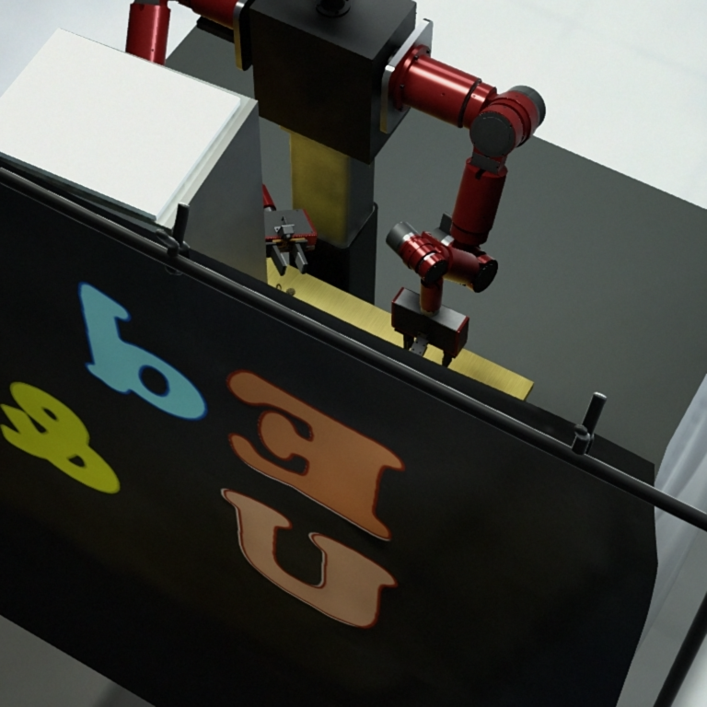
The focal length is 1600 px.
The white flat panel at x=144, y=159 is at a depth of 2.7m.
The point at x=428, y=106 is at a depth of 3.2m.
The point at x=302, y=194 is at a depth of 3.6m.
The point at x=122, y=199 is at a depth of 2.6m.
The point at x=196, y=98 is at a depth of 2.7m.
The point at x=55, y=176 is at a depth of 2.7m.
